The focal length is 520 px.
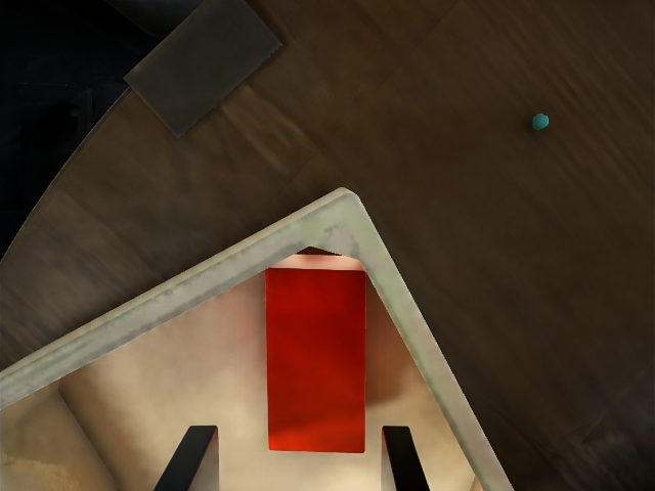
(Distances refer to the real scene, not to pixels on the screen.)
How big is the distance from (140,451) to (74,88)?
106.7 cm

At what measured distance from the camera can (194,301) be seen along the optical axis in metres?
0.128

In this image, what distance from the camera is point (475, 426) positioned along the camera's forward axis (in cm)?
13.2

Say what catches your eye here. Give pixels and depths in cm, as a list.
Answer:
- red block [300, 375]: 15.6 cm

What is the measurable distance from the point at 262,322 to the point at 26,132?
3.671 ft

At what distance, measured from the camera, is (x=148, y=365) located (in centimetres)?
18.5

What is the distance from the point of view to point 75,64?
3.899 ft

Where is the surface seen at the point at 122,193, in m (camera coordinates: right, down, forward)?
(-0.072, -0.018, 0.184)

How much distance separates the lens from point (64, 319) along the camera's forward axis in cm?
19.0

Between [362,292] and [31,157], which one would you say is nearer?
[362,292]

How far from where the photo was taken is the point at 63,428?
0.592ft

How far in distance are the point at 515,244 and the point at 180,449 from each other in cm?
13.0

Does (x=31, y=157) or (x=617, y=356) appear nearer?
(x=617, y=356)

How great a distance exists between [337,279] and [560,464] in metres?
0.122

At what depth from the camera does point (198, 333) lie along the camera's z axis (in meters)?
0.184

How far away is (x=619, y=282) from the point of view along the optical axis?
0.620 ft

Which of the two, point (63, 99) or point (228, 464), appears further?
point (63, 99)

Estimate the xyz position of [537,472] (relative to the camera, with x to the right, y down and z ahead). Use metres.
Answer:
(0.080, 0.086, 0.199)
